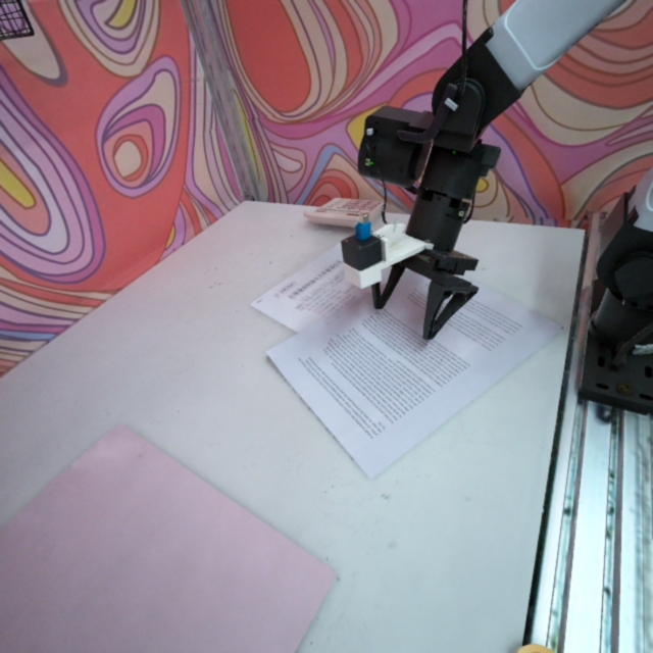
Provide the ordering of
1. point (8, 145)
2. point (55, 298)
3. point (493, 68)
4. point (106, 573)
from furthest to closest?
1. point (55, 298)
2. point (8, 145)
3. point (106, 573)
4. point (493, 68)

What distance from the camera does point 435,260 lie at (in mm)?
393

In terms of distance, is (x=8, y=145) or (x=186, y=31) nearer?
(x=8, y=145)

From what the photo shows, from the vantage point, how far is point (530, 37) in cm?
29.2

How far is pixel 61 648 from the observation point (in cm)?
29.8

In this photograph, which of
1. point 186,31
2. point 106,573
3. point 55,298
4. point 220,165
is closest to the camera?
point 106,573

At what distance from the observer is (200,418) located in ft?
1.47

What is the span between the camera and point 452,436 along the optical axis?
0.38 meters

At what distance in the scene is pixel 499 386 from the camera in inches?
16.39

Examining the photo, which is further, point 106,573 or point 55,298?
point 55,298

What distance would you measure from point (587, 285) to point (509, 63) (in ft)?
1.09

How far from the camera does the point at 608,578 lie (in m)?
0.29

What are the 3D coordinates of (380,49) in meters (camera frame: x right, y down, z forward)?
(0.088, -0.455, 0.635)

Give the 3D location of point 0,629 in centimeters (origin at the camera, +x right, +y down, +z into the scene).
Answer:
(-26.6, 24.7, 31.6)

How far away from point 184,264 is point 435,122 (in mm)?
536

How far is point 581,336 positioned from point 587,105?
0.35 metres

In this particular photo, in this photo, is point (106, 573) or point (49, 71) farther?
point (49, 71)

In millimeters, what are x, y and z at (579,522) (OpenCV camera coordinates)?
(204, 159, 312)

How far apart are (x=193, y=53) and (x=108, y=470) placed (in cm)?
78.9

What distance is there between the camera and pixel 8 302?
592 millimetres

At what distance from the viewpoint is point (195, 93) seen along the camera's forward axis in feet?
2.61

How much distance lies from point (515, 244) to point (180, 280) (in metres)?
0.57

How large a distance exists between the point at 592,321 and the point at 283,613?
1.403 ft
